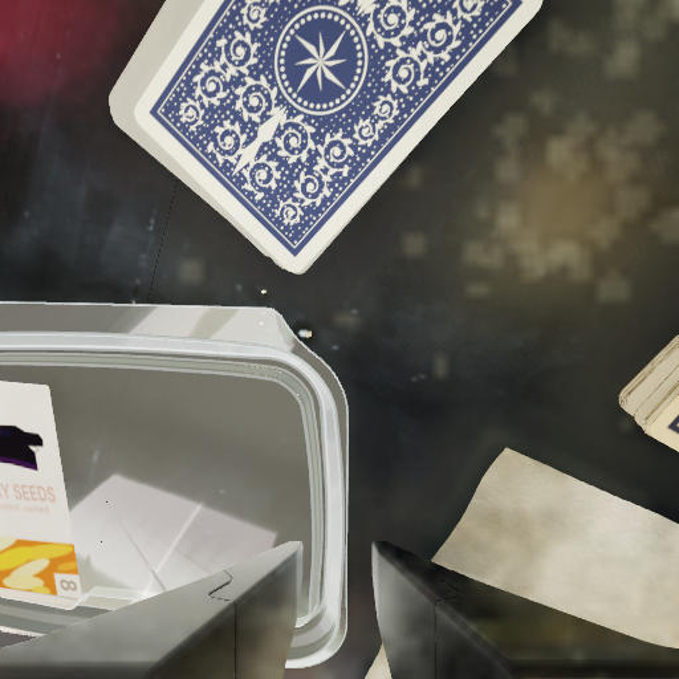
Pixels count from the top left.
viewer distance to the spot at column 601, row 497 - 3.8 inches
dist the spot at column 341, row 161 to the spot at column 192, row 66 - 1.8 inches
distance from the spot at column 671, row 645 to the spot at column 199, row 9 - 9.2 inches
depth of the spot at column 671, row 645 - 4.3 inches
